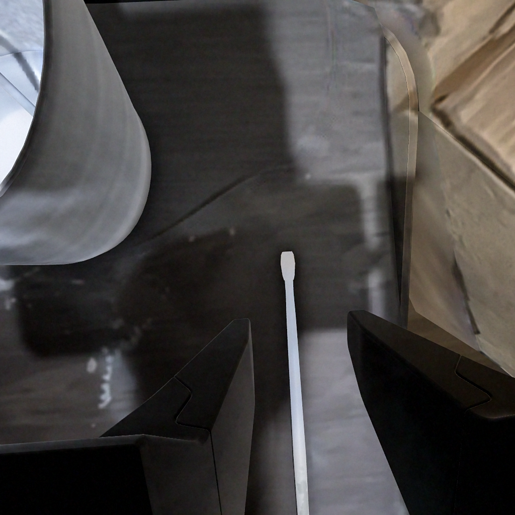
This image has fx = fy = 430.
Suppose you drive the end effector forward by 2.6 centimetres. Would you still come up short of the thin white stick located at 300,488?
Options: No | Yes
Yes
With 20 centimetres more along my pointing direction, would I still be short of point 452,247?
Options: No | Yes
No
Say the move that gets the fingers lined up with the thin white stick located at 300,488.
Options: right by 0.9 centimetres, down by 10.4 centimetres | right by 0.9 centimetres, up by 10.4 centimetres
right by 0.9 centimetres, down by 10.4 centimetres
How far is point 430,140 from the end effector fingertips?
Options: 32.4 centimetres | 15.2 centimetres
15.2 centimetres
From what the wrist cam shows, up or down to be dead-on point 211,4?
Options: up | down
up
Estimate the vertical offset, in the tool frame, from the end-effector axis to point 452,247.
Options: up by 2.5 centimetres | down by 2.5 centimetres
down by 2.5 centimetres
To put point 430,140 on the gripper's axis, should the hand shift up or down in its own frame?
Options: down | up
up
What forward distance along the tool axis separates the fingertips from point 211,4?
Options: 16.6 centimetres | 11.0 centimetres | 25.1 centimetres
11.0 centimetres
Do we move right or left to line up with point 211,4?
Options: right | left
left
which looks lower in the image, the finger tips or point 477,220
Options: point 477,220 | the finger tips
the finger tips
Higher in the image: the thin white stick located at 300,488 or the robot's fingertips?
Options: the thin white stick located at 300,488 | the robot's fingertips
the robot's fingertips
